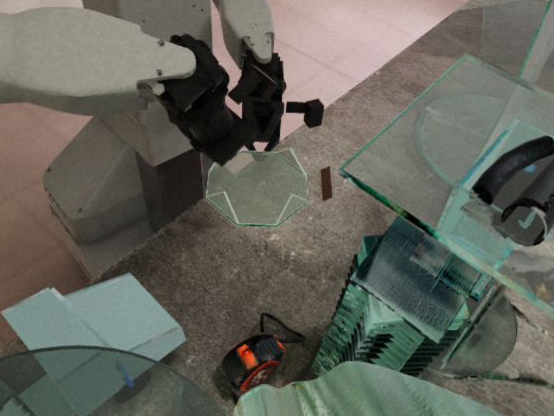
Q1. Which has the larger distance to the camera, the point at (x=415, y=270) or the point at (x=446, y=357)?
A1. The point at (x=446, y=357)

Q2. Which has the larger distance to the camera, the point at (x=343, y=377) or the point at (x=153, y=120)?
A2. The point at (x=153, y=120)

Q3. Which has the larger distance to the camera, the point at (x=127, y=55) or the point at (x=224, y=135)?
A3. The point at (x=224, y=135)

Q4. Can you measure the point at (x=415, y=270) to the point at (x=224, y=135)? No need to be exact.
A4. 12 inches

Q5. Estimate the camera's range to the point at (x=125, y=209). No need to be exact.
A5. 54 inches

Q6. Could you tell me how far apart the point at (x=446, y=357) and the point at (x=343, y=377) really are? No need to be exact.
A6. 15 inches

